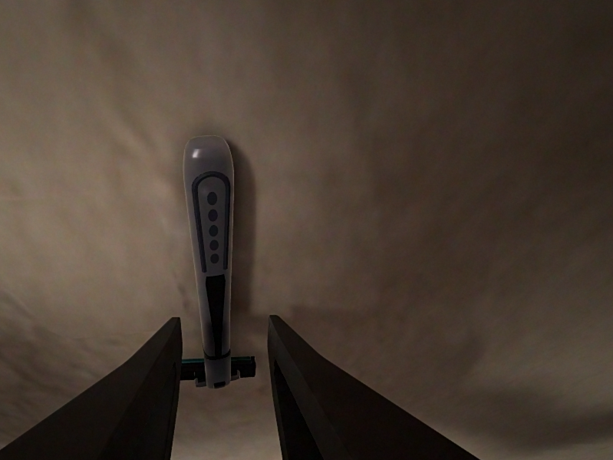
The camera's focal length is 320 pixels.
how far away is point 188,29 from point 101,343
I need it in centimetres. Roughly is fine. Roughly 13 centimetres
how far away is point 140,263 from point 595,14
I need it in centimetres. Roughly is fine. Roughly 13 centimetres
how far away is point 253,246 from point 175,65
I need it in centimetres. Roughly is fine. Roughly 6 centimetres
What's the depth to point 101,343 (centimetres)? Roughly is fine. Roughly 12 centimetres
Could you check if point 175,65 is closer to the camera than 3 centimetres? No
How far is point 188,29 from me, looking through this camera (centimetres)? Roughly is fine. Roughly 6 centimetres
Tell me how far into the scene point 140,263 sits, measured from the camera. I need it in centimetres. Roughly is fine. Roughly 10 centimetres
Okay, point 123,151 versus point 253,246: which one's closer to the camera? Point 123,151
